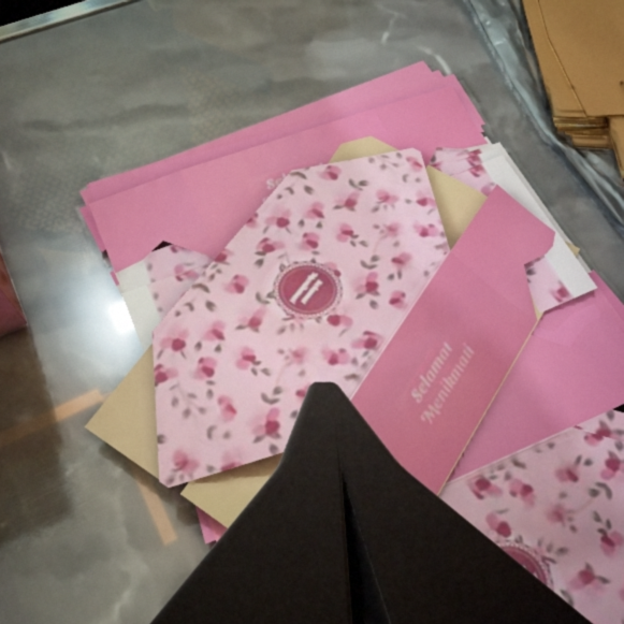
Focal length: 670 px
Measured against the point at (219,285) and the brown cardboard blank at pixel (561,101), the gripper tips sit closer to the point at (219,285).
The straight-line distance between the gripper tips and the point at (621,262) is 0.392 metres.
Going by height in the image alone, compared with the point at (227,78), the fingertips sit lower.
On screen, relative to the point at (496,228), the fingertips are lower.
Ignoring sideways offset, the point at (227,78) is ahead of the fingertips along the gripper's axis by 0.434 metres.
